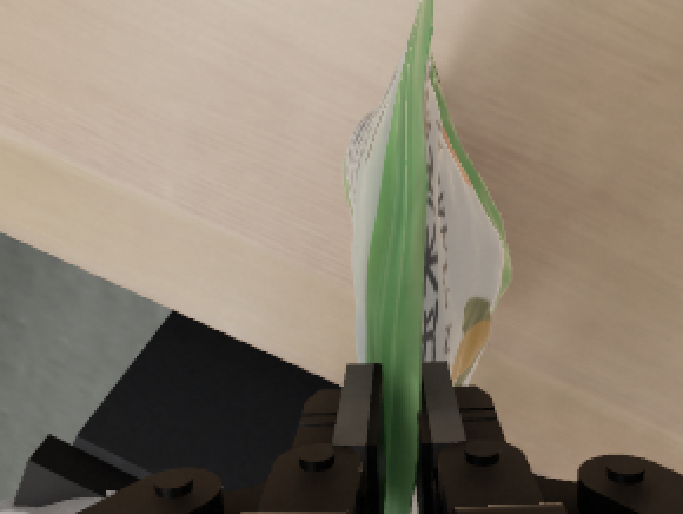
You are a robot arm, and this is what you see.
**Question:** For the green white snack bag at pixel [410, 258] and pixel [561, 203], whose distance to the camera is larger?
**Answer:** pixel [561, 203]

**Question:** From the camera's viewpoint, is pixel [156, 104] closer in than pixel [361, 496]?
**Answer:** no

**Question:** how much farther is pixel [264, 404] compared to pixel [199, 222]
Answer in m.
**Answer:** about 0.179 meters

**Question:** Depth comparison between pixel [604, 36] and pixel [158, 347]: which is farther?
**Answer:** pixel [158, 347]

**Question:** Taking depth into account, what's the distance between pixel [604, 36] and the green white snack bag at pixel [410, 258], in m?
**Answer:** about 0.208 meters

